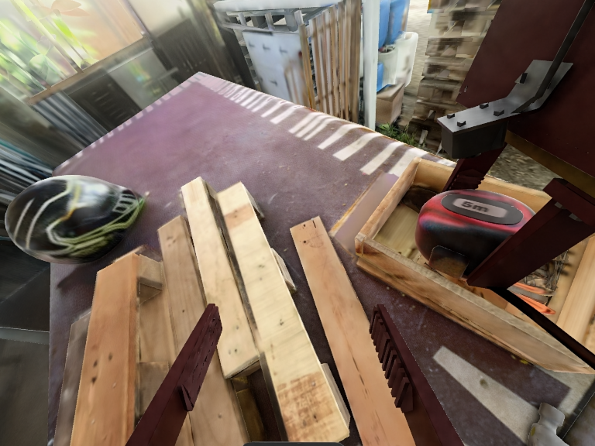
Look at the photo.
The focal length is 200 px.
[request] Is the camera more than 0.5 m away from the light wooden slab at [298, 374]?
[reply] Nope
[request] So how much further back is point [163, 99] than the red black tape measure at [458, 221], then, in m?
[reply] 1.219 m
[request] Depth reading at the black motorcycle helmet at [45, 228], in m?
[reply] 0.573 m
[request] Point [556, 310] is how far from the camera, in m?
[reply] 0.317 m
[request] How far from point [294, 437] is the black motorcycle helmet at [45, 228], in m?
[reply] 0.810 m
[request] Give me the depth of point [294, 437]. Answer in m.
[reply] 0.276 m
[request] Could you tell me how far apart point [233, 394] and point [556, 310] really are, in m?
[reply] 0.530 m
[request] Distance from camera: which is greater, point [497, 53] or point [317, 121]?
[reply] Point [317, 121]
